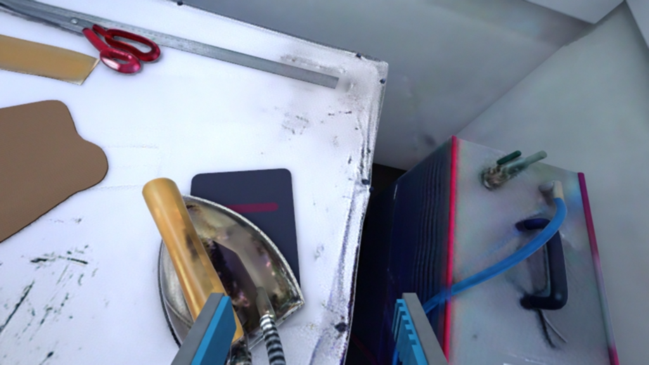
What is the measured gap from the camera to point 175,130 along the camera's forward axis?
0.377 m

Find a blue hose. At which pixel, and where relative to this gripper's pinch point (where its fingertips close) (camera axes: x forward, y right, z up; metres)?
[480, 277], offset (0.201, 0.208, -0.063)

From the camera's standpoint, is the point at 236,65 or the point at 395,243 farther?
the point at 395,243

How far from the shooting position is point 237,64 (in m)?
0.441

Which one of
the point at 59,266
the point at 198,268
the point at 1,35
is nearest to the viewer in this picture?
the point at 198,268

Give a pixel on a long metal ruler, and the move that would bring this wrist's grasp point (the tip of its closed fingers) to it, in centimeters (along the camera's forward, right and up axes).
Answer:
(326, 80), offset (34.5, 0.8, 25.4)

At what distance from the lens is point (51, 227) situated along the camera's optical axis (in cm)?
30.5

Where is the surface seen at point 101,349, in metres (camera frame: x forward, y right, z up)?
(0.270, -0.250, -0.187)

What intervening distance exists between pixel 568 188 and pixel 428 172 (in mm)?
238

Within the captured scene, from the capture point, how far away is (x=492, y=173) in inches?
15.27

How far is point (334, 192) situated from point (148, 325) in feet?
0.938

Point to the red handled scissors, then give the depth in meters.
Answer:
(104, 53), 0.391 meters

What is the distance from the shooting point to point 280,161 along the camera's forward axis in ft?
1.260

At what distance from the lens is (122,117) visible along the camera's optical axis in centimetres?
37.2

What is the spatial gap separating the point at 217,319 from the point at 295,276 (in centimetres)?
23.7

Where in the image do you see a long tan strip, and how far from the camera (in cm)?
[64,70], 38.4 cm

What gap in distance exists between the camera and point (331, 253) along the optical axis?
13.56 inches

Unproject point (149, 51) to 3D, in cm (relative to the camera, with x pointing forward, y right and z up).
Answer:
(42.3, -30.8, 23.1)

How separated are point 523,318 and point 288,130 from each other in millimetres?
451

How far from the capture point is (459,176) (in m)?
0.408
